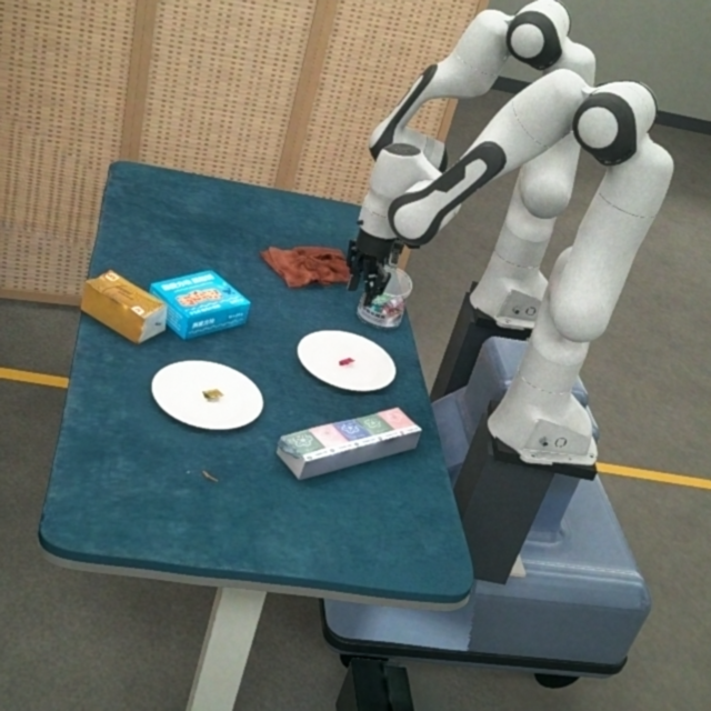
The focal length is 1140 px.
**How far is the gold tissue pack at (141, 310) from the brown cloth at (312, 264)? Tell me briefly.**
1.8 ft or so.

**I'd like the distance from the camera to the blue cookie box at (192, 309). Tell me briefly.**
Roughly 7.4 ft.

**Pixel (479, 176) from the blue cookie box at (192, 309), distance? Tell me briefly.**
Best guess: 2.1 ft.

